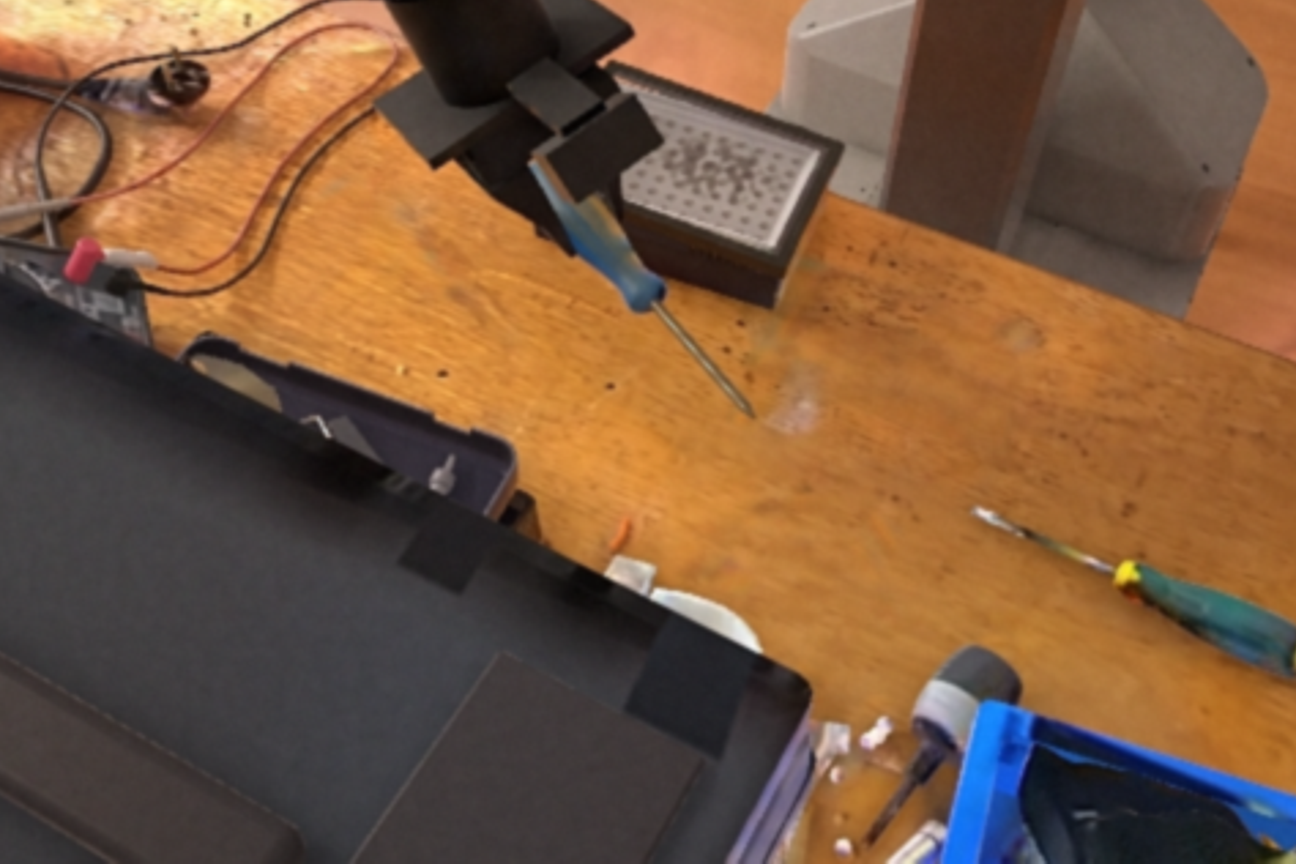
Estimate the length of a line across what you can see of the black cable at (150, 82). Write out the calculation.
True size ≈ 7.4 cm
Edges: (84, 82), (209, 82)
Size in pixels = 209 − 84 = 125 px
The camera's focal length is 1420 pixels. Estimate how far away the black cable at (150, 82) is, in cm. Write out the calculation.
Distance from the camera = focal length × true size / size in pixels = 1420 × 7.4 / 125 = 84.1 cm
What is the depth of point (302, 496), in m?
0.43
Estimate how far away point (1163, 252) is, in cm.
145.8
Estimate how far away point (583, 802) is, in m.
0.37
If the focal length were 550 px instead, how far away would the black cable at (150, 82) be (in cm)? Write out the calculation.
Distance from the camera = focal length × true size / size in pixels = 550 × 7.4 / 125 = 32.6 cm
